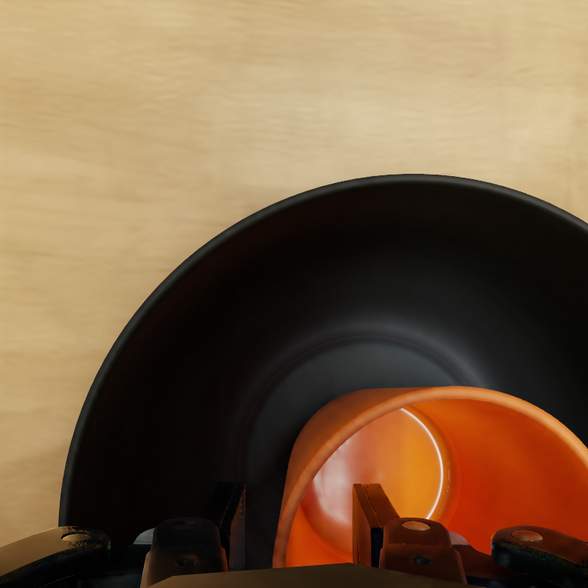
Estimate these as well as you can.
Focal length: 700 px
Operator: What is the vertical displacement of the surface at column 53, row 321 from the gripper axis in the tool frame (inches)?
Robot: Up by 1.9in.
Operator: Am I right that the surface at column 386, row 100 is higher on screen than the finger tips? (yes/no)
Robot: Yes.
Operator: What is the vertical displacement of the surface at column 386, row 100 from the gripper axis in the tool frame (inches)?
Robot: Up by 4.9in.
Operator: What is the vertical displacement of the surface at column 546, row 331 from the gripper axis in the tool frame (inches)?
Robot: Up by 1.8in.
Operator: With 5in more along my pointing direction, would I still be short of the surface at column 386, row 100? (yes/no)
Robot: No.
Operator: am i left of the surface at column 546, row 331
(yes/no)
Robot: Yes.
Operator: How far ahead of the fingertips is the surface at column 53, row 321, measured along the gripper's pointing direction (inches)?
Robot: About 2.1in.
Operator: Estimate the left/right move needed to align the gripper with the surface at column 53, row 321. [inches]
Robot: Left by 3.1in.
